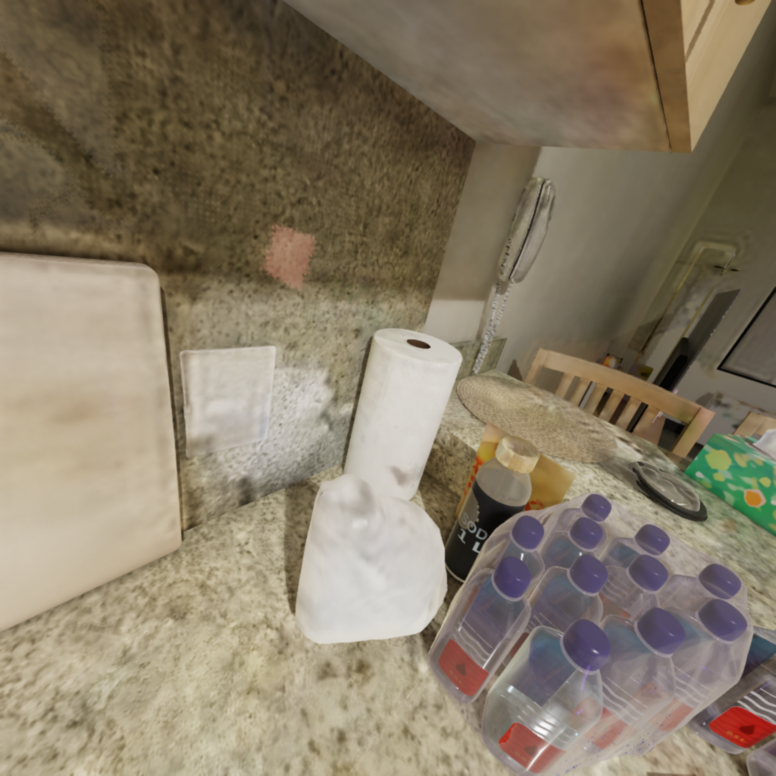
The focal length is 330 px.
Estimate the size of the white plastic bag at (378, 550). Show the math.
Actual span ≈ 14.4 cm
Opposite edges: (363, 640), (388, 495)
Apparent span = sqrt((388 - 363)^2 + (640 - 495)^2) = 147 px
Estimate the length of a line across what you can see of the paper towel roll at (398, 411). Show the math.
Actual span ≈ 13.8 cm
Opposite edges: (359, 399), (438, 425)
Apparent span = sqrt((438 - 359)^2 + (425 - 399)^2) = 83 px
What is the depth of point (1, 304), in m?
0.232
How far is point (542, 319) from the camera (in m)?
1.254
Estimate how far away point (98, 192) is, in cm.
25.9
